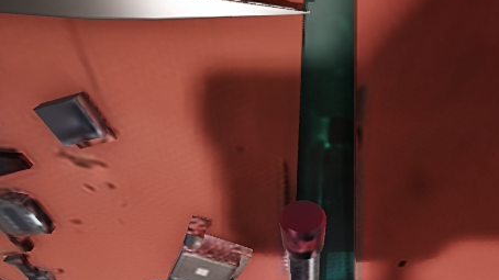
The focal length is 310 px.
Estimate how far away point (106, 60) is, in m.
0.082
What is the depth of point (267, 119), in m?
0.091
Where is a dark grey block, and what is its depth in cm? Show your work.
Location: (85, 126)
Opposite edges: (56, 99), (92, 145)
Span in the image = √((92 - 56)² + (145 - 99)²) = 58 px
Physical span ≈ 1.7 cm
Depth = focal length × physical span / span in the image = 310 × 1.7 / 58 = 9.1 cm
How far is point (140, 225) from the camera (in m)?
0.120
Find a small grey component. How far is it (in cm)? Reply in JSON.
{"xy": [20, 214], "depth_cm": 11.1}
